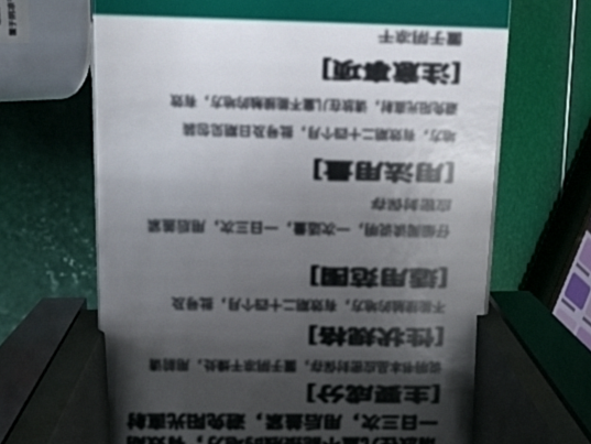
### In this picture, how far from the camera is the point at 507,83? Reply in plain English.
I'd estimate 250 mm.

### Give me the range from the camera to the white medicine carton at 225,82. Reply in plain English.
It's 66 mm away.

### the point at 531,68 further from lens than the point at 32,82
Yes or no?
yes

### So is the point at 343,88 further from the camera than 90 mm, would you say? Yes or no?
no

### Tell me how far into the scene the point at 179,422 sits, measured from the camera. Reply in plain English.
Roughly 70 mm.

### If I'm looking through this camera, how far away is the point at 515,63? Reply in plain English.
It's 251 mm away.

